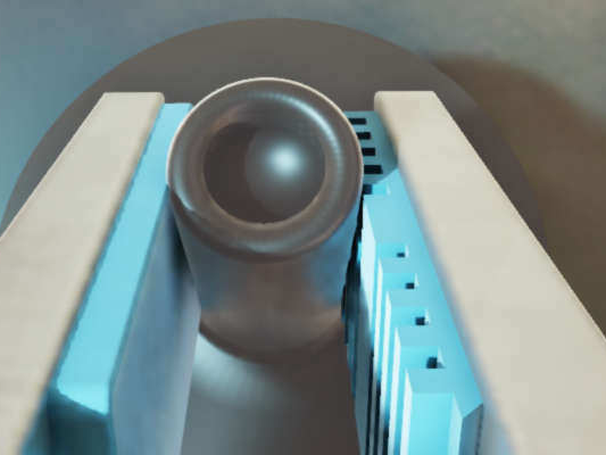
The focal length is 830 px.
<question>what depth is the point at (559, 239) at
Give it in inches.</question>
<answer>5.4</answer>
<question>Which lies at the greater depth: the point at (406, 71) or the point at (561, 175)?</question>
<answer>point at (561, 175)</answer>
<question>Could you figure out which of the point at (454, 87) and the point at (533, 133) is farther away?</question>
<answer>point at (533, 133)</answer>
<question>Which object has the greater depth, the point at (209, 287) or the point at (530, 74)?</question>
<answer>point at (530, 74)</answer>
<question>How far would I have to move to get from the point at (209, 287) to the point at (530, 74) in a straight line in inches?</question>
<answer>3.6</answer>
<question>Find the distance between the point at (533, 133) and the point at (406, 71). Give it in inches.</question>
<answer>1.9</answer>
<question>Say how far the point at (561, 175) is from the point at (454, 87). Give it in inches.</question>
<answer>1.8</answer>
